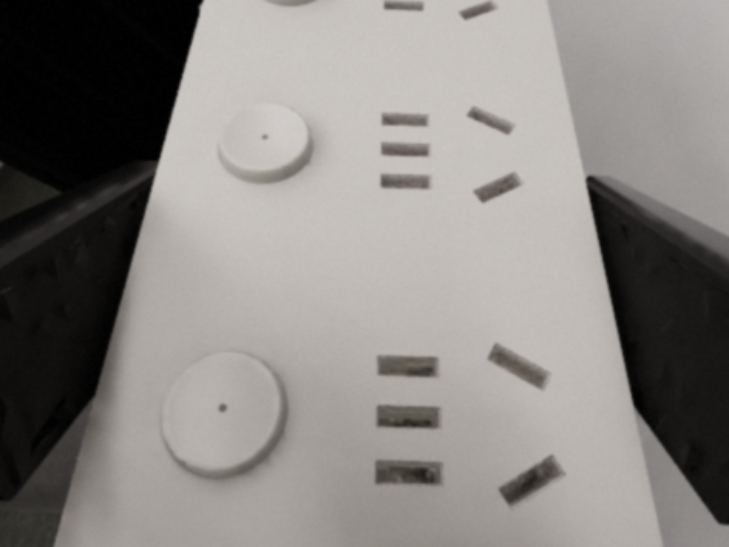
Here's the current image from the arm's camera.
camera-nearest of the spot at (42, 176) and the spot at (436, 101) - The spot at (436, 101)
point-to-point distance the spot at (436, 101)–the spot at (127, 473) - 7.1 cm
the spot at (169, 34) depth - 123.5 cm
